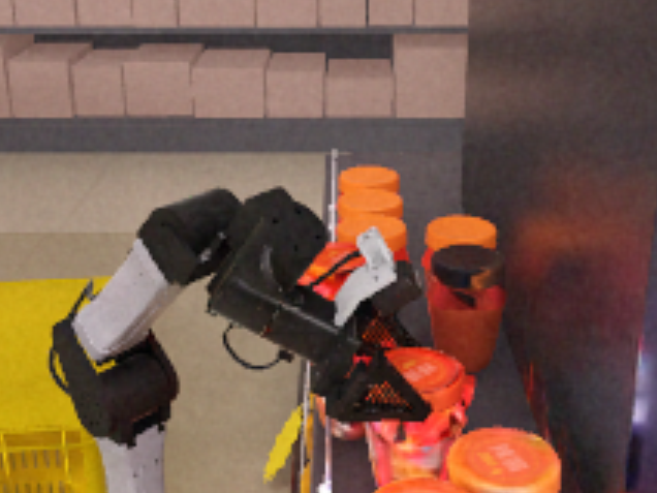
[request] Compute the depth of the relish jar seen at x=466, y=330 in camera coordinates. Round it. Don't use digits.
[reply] one hundred seven centimetres
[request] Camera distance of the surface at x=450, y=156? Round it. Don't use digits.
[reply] one hundred eighty-seven centimetres
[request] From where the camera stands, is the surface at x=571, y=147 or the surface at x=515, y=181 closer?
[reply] the surface at x=571, y=147
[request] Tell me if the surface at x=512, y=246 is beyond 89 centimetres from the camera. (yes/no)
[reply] yes
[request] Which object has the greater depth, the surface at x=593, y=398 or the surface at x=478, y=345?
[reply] the surface at x=478, y=345
